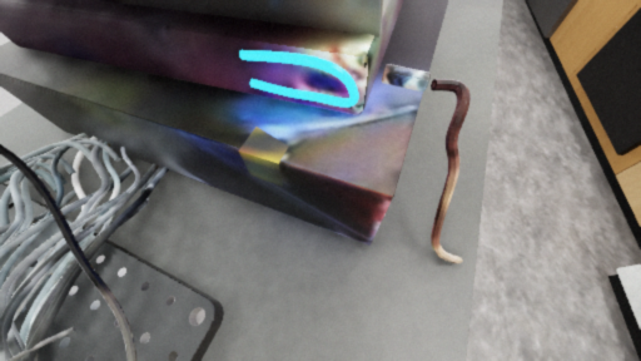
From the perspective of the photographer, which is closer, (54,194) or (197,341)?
(197,341)

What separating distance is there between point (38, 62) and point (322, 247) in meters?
0.308

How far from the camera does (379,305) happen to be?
0.585 ft

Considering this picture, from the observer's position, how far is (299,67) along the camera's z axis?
0.134 metres

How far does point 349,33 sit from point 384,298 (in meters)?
0.185

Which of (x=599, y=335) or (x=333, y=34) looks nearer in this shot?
(x=333, y=34)

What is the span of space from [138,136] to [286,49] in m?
0.157

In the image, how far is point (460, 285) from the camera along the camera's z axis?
0.183 metres

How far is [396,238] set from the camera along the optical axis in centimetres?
20.4

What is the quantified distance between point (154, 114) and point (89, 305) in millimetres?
151

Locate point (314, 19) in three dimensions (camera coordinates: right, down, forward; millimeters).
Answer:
(-3, -89, 129)

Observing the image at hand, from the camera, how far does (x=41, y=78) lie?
19.7 centimetres

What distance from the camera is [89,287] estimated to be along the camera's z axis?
180 millimetres

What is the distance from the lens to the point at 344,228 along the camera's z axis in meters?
0.190

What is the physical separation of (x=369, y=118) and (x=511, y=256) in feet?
4.008

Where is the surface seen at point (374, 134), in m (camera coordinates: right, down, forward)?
(0.034, -0.029, 0.146)

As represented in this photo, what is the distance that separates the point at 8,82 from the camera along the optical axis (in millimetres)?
216

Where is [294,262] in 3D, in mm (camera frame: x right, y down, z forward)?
(-22, 70, 198)

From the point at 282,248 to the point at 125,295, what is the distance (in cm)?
12.1

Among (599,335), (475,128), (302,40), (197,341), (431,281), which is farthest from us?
(599,335)

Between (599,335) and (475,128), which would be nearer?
(475,128)

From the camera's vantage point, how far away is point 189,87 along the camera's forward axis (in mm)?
181

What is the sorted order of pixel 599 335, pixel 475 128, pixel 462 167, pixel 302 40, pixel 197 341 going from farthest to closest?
pixel 599 335
pixel 475 128
pixel 462 167
pixel 197 341
pixel 302 40
